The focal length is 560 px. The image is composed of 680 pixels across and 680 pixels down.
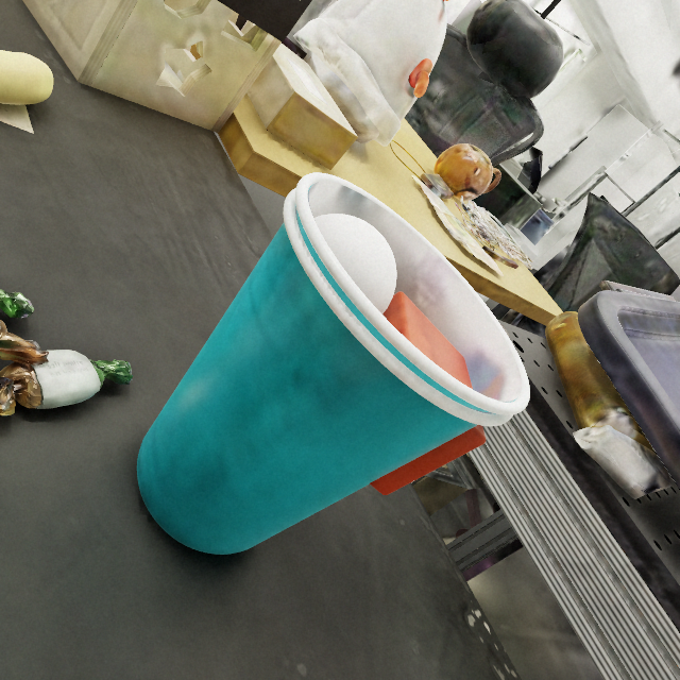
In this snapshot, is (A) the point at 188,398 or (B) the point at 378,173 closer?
(A) the point at 188,398

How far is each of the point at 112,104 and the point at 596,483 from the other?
402 mm

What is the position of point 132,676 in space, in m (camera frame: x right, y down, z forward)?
(-0.060, 0.098, 0.164)

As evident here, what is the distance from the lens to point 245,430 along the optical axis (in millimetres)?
165

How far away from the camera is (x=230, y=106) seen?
19.27 inches

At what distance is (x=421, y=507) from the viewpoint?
12.84 inches

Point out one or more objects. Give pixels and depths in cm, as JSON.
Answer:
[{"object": "wrapped candies", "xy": [12, 308], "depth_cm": 21.0}, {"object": "candy", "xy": [69, 374], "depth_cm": 20.3}, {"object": "blue cup", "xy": [206, 463], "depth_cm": 17.7}]

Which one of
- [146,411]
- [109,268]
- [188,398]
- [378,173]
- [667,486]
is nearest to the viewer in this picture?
[188,398]

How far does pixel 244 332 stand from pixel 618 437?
0.239 meters

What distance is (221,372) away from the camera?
16.9 cm

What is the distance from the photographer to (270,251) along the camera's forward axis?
0.537ft

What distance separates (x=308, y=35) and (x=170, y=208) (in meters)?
0.395

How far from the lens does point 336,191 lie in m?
0.189

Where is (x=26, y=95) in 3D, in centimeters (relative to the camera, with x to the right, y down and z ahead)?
(-16.9, -13.2, 30.3)

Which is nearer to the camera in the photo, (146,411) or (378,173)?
(146,411)

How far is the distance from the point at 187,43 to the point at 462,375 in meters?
0.355

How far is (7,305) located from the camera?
21.1 centimetres

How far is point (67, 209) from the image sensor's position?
28.7 cm
